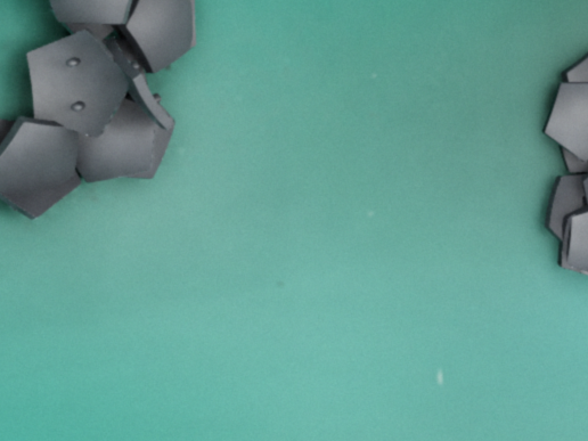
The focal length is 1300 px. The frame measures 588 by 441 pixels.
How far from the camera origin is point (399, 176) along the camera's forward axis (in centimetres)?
29.0

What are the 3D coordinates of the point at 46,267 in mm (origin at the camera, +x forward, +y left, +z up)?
(254, 48, -9)

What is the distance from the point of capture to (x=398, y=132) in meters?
0.289

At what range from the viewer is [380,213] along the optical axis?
0.288 metres

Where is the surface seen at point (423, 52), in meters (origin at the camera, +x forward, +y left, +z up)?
(0.291, -0.029, 0.038)

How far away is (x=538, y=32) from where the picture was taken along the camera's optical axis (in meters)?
0.306

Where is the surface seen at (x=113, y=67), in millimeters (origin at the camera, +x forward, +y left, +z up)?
(237, 33, 28)

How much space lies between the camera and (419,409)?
0.296 m

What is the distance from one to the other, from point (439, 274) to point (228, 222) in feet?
0.179

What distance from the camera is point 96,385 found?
0.260m

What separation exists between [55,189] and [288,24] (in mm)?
63

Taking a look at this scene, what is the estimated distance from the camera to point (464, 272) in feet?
0.984

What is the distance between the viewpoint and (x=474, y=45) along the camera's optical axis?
0.298 meters

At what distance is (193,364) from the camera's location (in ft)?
0.885
